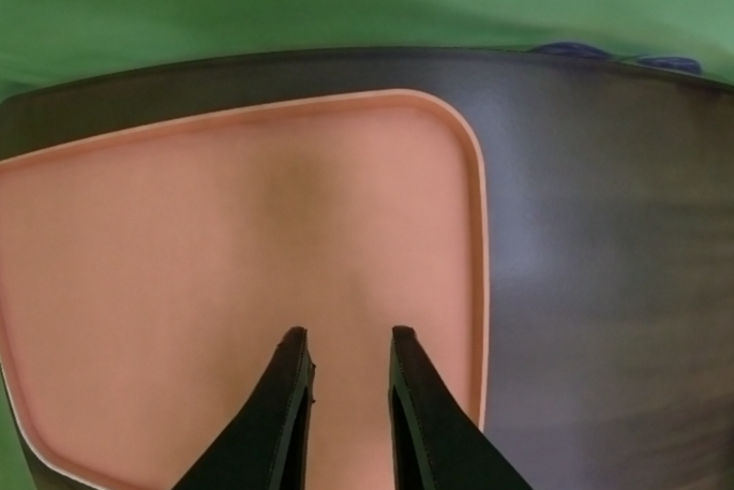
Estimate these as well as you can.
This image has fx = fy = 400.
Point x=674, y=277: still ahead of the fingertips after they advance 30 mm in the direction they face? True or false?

True.

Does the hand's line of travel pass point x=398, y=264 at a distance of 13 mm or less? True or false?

False.

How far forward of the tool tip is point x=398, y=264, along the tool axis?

About 57 mm.

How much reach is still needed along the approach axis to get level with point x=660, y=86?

About 120 mm.

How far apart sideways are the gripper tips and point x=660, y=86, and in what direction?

181 mm to the right.

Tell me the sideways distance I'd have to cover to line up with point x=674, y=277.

191 mm to the right.

